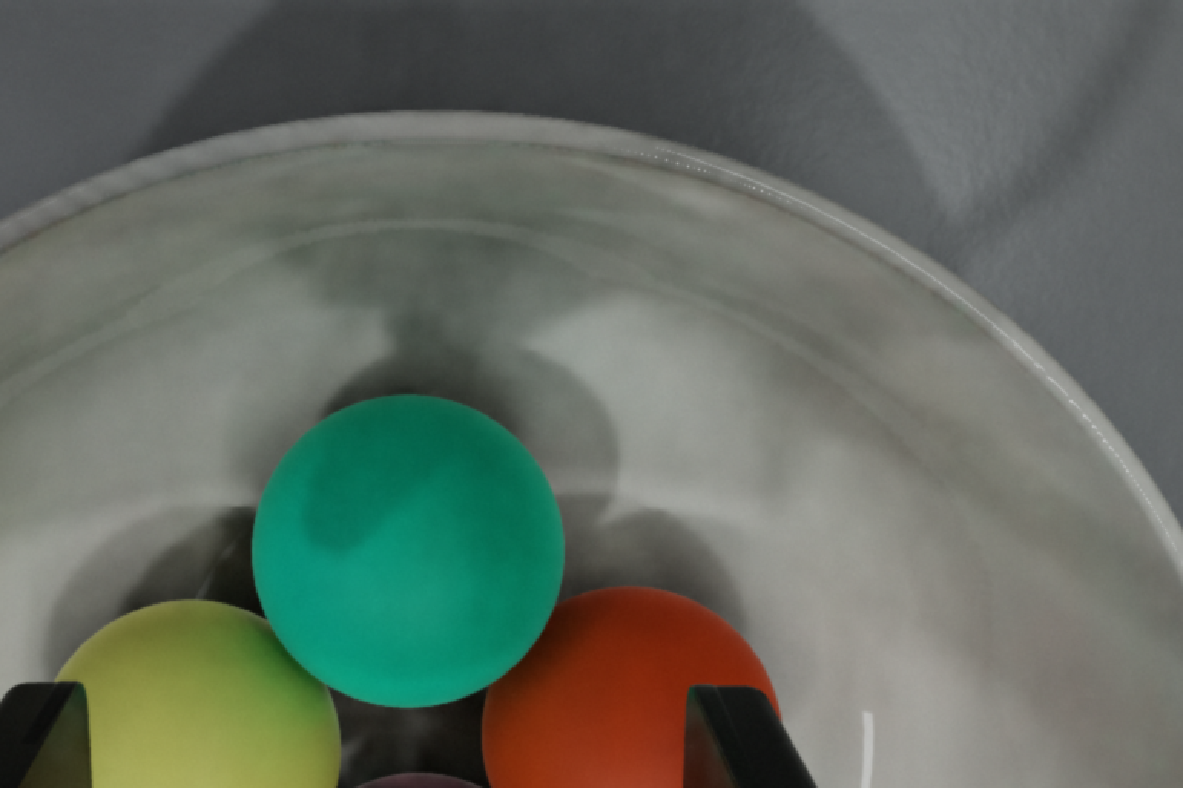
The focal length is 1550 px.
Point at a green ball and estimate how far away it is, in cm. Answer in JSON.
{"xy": [395, 506], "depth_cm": 18.1}
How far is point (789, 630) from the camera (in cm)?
21.8
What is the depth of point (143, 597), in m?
0.220
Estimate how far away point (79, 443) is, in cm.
20.4
